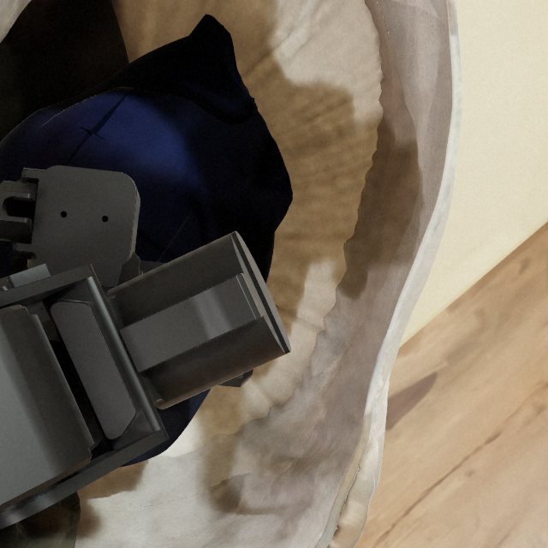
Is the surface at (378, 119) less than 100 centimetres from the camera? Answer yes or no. yes
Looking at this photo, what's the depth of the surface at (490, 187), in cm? around 83.4 centimetres
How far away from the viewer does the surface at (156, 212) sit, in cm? around 57.2 centimetres
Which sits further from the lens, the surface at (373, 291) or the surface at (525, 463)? the surface at (525, 463)
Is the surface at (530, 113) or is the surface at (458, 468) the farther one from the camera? the surface at (458, 468)
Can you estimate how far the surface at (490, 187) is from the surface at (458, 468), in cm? around 56.1 centimetres
